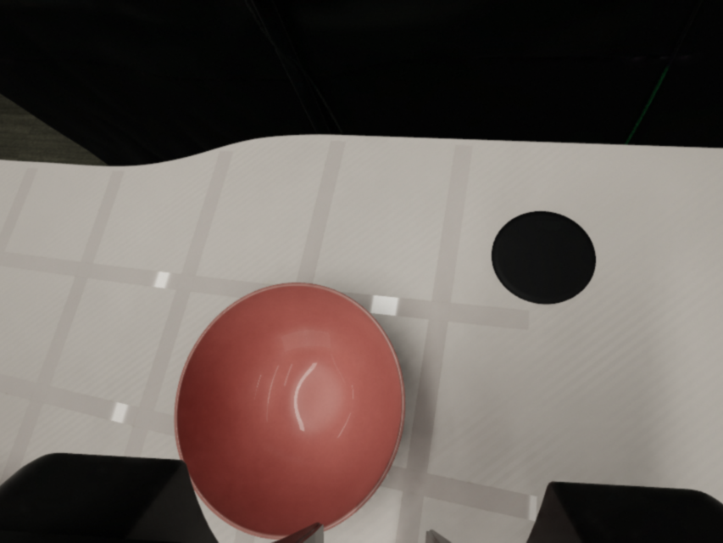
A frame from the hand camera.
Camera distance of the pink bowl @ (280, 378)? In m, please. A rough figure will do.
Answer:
0.25 metres
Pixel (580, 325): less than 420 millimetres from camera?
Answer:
yes
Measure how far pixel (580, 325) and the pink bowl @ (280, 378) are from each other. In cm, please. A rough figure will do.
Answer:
18 centimetres
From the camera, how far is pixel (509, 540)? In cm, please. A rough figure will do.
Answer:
21 centimetres
